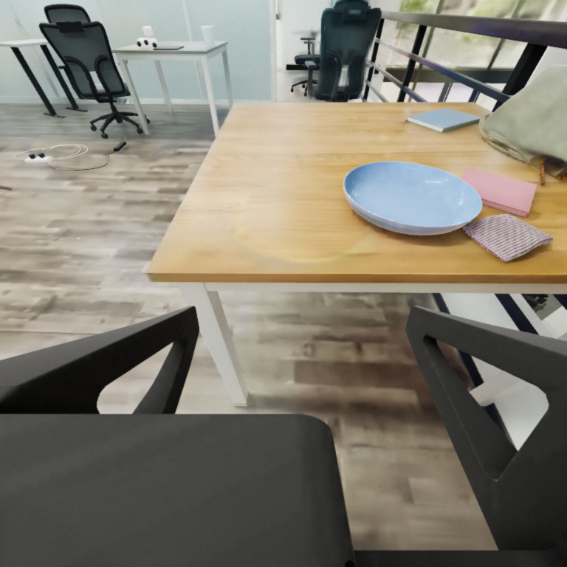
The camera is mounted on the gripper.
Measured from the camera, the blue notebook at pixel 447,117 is 869 millimeters away.
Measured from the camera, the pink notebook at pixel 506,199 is 511 millimeters away.
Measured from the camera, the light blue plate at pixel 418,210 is 496 millimeters away.
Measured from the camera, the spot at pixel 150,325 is 80 millimeters away.
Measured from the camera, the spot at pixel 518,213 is 492 millimeters away.
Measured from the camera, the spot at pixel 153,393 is 92 millimeters away.
